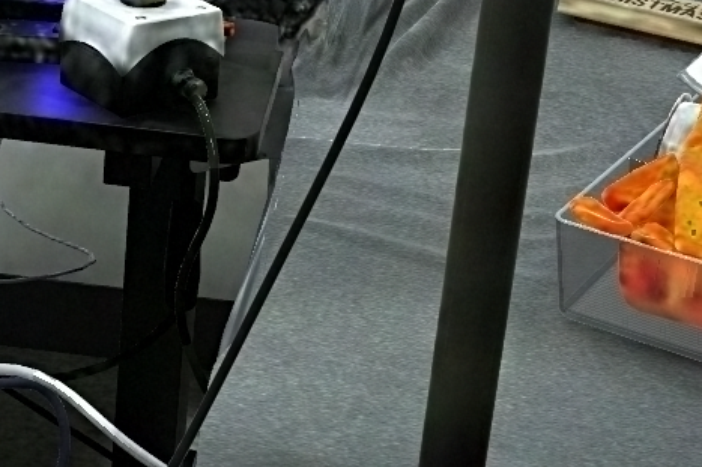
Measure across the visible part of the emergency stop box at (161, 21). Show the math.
Physical span ~ 10.4 cm
Endpoints: (60, 21), (222, 21)
Span in pixels = 222 - 60 = 162 px
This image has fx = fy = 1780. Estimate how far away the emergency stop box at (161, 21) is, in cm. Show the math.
Depth = focal length * physical span / span in pixels = 1780 * 10.4 / 162 = 114.3 cm
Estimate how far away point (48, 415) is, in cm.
149.3
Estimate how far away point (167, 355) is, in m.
1.444
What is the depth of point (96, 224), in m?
2.243
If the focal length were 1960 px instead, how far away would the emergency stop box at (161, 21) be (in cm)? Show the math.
Depth = focal length * physical span / span in pixels = 1960 * 10.4 / 162 = 125.8 cm
